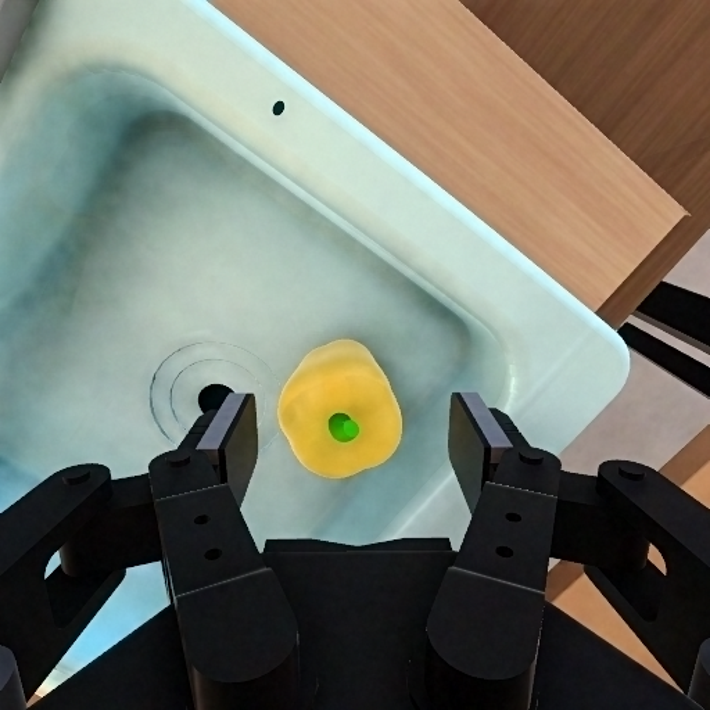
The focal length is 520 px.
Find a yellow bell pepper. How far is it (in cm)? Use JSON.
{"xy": [355, 407], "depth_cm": 17.8}
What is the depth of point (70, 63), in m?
0.141
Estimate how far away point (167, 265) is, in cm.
21.3
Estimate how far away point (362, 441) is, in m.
0.183
